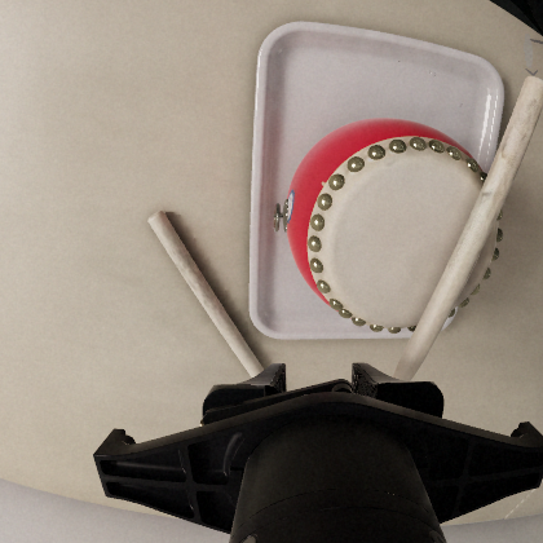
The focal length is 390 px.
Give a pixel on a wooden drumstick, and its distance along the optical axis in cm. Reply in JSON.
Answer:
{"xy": [207, 294], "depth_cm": 31.9}

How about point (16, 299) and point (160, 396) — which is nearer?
point (16, 299)

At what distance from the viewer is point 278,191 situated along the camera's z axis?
0.30 m

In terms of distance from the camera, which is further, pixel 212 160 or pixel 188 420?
pixel 188 420

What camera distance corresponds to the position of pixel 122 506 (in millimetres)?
467

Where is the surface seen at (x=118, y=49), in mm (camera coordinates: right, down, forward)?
(-116, -169, 245)

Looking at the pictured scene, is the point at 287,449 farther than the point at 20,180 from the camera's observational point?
No

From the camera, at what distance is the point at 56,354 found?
1.151ft

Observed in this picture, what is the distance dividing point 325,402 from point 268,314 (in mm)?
234

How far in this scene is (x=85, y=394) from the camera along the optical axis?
374 millimetres

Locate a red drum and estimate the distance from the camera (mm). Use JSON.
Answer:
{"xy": [375, 173], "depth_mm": 188}

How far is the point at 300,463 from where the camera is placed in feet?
0.28

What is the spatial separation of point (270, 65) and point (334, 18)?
62 millimetres

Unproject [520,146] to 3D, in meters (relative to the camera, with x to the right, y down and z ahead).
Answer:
(0.127, -0.070, 0.167)

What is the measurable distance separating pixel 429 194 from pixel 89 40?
264 millimetres

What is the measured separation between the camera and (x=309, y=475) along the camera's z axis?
79mm

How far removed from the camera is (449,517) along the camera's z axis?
0.353 feet

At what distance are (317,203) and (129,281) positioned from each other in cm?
19.6

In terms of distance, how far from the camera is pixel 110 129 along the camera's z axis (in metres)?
0.27
